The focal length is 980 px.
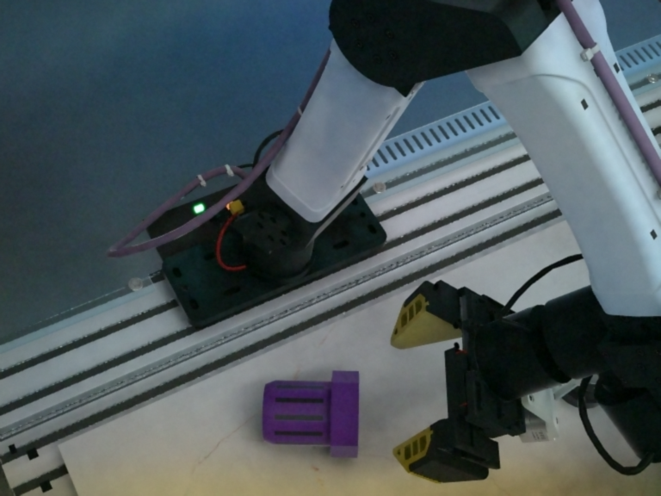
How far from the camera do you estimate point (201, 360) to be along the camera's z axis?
2.793ft

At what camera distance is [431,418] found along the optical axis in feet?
2.732

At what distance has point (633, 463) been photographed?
2.730 ft

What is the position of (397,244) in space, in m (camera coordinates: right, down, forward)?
(0.063, -0.003, 0.928)

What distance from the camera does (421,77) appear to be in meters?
0.528

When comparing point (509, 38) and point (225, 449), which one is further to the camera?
point (225, 449)

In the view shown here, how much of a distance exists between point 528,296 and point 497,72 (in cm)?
43.8

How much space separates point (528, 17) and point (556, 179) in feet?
0.344

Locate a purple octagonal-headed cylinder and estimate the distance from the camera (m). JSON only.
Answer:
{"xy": [302, 418], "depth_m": 0.765}

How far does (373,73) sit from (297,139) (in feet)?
0.475

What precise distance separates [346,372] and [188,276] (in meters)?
0.169

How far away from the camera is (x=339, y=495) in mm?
789

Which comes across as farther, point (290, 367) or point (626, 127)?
point (290, 367)

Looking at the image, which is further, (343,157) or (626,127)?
(343,157)

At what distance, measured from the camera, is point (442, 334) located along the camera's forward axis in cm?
76.4

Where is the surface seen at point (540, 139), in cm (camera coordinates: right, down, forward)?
(11.3, -5.8, 52.7)

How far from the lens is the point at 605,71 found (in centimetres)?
50.1

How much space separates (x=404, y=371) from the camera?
0.853m
